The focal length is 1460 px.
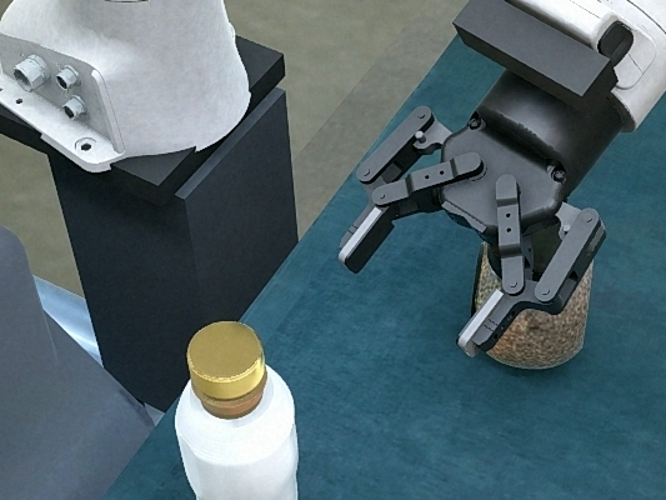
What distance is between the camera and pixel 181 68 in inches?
42.19

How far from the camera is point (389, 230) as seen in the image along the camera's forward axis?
86.7 centimetres

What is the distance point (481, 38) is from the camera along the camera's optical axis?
2.596ft

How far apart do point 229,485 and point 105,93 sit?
0.40m

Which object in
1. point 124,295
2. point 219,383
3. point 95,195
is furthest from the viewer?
point 124,295

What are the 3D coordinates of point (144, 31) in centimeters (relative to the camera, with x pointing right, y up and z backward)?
(-13.4, 15.5, -104.0)

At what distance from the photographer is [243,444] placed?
746mm

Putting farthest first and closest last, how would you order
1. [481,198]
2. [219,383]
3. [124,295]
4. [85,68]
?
[124,295] > [85,68] > [481,198] > [219,383]

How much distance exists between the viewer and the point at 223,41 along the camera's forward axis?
3.606ft

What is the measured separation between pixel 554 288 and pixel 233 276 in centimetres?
48.7

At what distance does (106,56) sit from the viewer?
1054 millimetres

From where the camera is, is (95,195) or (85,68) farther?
(95,195)

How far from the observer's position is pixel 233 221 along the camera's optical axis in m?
1.20

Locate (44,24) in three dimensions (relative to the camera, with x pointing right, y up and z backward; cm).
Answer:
(-21.5, 16.8, -108.8)

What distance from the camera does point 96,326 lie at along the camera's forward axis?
4.407 ft

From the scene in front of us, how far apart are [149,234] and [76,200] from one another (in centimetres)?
7.5

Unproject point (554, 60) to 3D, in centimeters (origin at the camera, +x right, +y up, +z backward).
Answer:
(11.7, 10.0, -77.1)

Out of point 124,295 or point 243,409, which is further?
point 124,295

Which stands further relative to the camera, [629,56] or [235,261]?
[235,261]

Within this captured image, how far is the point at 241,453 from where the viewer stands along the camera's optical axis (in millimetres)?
748

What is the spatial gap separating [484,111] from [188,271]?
0.42 m

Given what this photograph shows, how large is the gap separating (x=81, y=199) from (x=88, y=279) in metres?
0.11

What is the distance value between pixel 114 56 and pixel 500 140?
341 millimetres
